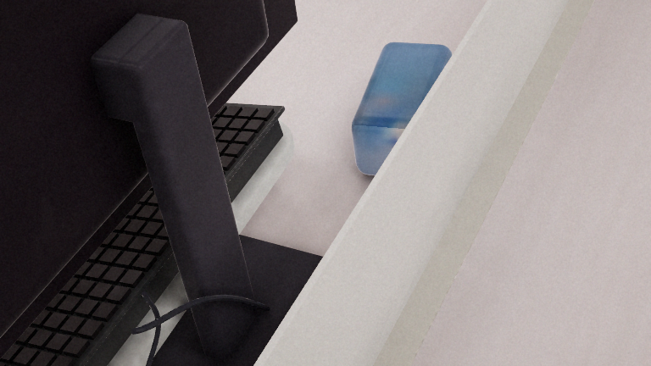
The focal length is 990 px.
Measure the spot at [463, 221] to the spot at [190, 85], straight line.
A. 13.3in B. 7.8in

A.

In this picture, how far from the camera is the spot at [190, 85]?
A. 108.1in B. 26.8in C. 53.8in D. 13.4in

B.

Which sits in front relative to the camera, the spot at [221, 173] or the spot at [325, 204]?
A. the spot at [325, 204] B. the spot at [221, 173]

B.

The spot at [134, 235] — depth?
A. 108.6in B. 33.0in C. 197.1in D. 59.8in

B.

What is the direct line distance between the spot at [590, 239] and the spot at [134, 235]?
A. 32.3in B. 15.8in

B.

